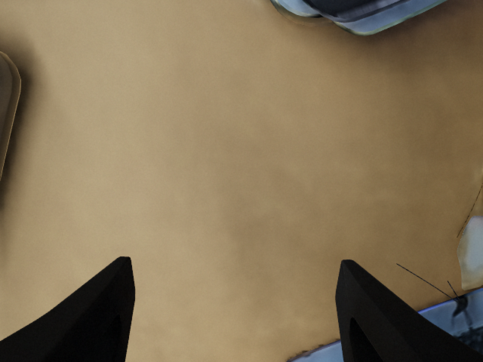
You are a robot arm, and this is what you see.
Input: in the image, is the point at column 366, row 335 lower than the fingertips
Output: Yes.
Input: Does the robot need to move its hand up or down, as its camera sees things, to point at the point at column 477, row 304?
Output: Down.
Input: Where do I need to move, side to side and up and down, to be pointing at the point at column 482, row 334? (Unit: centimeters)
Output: Right by 10.9 cm, down by 7.6 cm.
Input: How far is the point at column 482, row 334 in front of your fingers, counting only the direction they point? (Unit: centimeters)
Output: 4.3 cm.
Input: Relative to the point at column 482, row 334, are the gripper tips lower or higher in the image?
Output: Higher.
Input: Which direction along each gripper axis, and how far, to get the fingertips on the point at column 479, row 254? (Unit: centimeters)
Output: Right by 10.3 cm, down by 4.0 cm, forward by 5.5 cm.
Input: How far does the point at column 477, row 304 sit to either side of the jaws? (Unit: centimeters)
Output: Right by 10.5 cm.
